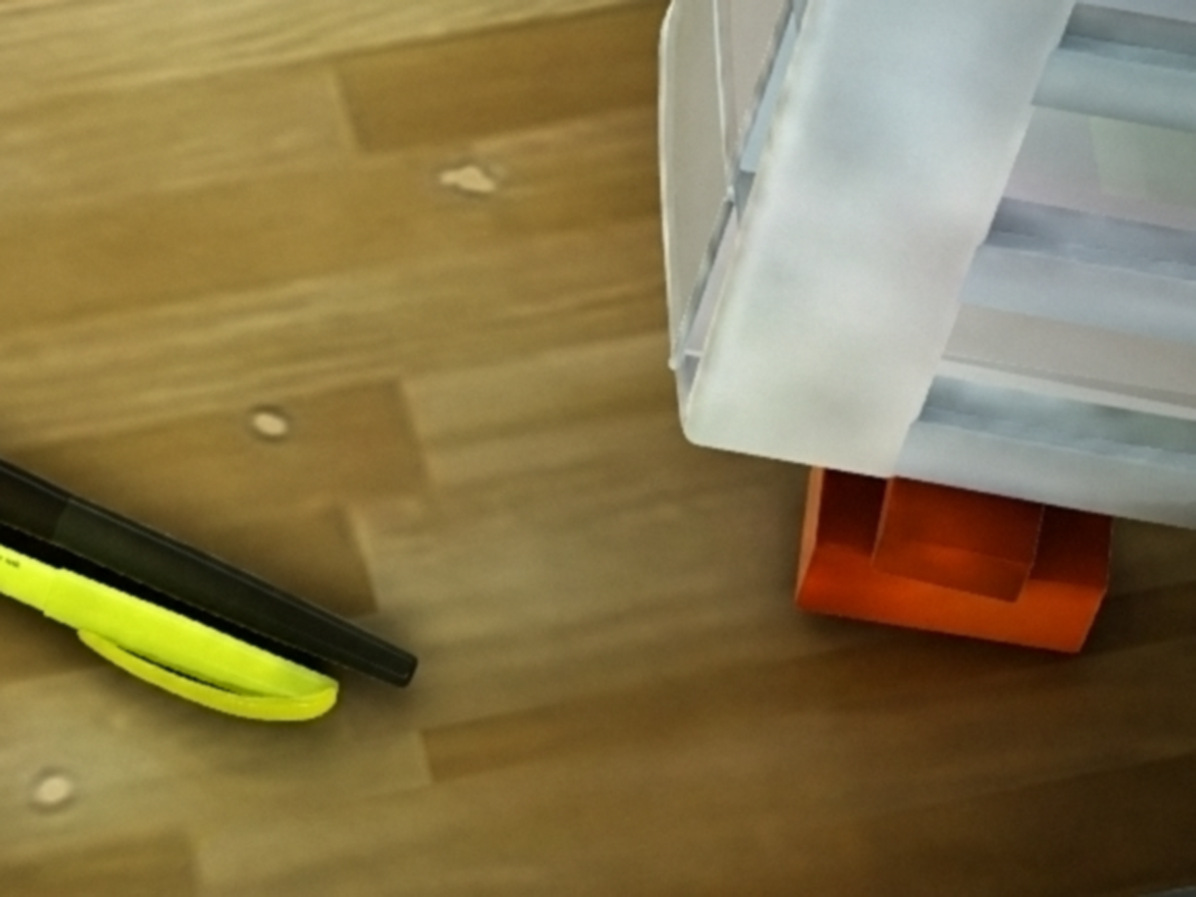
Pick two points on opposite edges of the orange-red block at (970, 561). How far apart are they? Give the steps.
True size ≈ 6.4 cm
Edges: (803, 535), (1106, 583)
Size in pixels = sqrt((1106 - 803)^2 + (583 - 535)^2) = 307 px
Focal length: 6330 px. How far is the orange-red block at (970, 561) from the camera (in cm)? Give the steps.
Depth = focal length * true size / size in pixels = 6330 * 6.4 / 307 = 132.0 cm
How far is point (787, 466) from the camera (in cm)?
136.0
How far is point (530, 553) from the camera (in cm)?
134.5
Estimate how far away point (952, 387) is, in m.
1.288
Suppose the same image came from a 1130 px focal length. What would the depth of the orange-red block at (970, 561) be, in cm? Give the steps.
Depth = focal length * true size / size in pixels = 1130 * 6.4 / 307 = 23.6 cm
